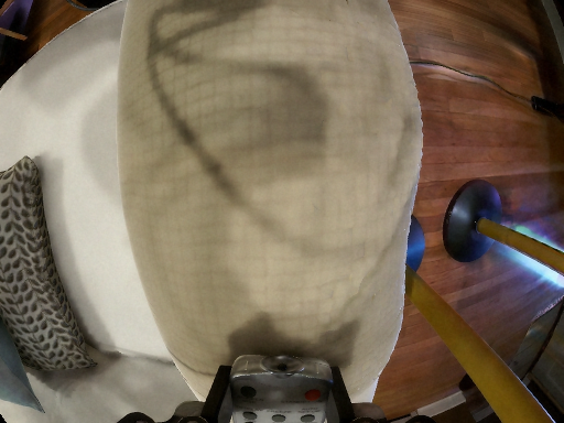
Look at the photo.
(1) closer to camera: pixel x=28, y=301 or the belt post seen at x=476, y=226? Use a full sentence.
Solution: Checking pixel x=28, y=301 against the belt post seen at x=476, y=226, the one with less depth is pixel x=28, y=301.
(2) Camera-to-pixel x=172, y=50 range? Use a full sentence.
Solution: In this image, the depth of pixel x=172, y=50 is roughly 82 millimetres.
(3) is pixel x=308, y=86 further away than 61 millimetres from cam
Solution: yep
(4) Estimate how far the belt post seen at x=476, y=226 lies from pixel x=28, y=301 in the physical scene. Use a full sentence.
Solution: Taking depth into account, pixel x=28, y=301 and the belt post seen at x=476, y=226 are 1312 millimetres apart.
